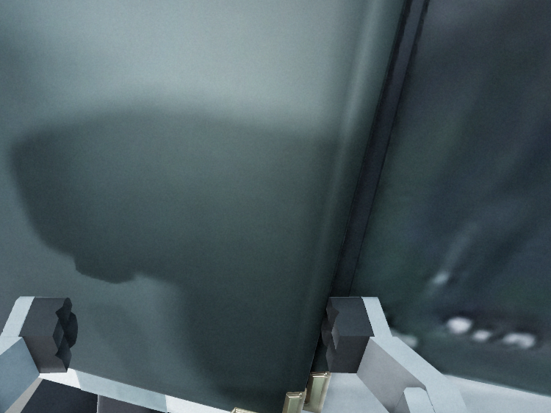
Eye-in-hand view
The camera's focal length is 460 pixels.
How far in front of the end effector tip, along its axis, is pixel (109, 9)? Answer in a sentence.
Answer: Pixel (109, 9) lies ahead of the gripper tips, along the gripper axis, by 9mm.
Which direction and how far sideways to align the fingertips with pixel (109, 9)? Answer in a sentence.
Answer: With respect to the gripper tips, the lateral displacement of pixel (109, 9) is 17mm to the left.
Before grasping pixel (6, 297), should you move the gripper right? (yes/no)
Answer: no
Advance the TCP 60mm along its approach direction: would it remain short of pixel (6, 297)? (yes/no)
Answer: no
